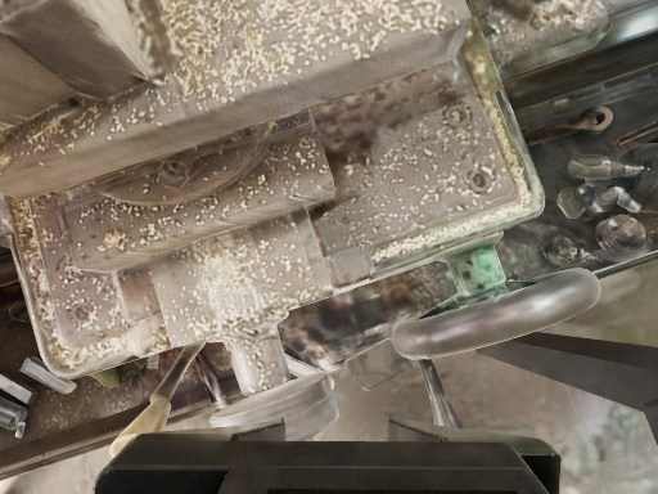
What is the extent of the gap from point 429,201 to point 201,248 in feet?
0.366

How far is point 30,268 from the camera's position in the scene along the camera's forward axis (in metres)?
0.257

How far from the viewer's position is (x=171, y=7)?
0.176 meters

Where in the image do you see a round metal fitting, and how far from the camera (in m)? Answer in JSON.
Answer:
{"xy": [555, 254], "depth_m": 0.476}

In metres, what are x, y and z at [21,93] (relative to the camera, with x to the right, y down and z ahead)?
(-0.095, -0.048, 0.157)

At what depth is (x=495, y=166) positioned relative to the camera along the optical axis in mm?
247

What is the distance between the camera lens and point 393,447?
0.083m

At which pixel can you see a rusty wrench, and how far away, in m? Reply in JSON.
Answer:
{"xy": [591, 118], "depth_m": 0.487}

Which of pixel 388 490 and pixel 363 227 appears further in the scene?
pixel 363 227

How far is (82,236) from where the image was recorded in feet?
0.712

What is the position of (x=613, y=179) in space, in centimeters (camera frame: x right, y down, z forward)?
(25.4, -6.0, 45.2)

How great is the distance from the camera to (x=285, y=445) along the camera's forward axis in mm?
83

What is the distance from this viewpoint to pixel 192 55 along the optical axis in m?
0.173

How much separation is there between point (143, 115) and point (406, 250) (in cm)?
13.5

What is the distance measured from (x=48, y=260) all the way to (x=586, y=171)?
408mm

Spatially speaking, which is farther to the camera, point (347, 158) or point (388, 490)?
point (347, 158)

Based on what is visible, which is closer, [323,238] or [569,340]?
[323,238]

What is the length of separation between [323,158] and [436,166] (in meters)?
0.064

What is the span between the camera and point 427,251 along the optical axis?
0.802 ft
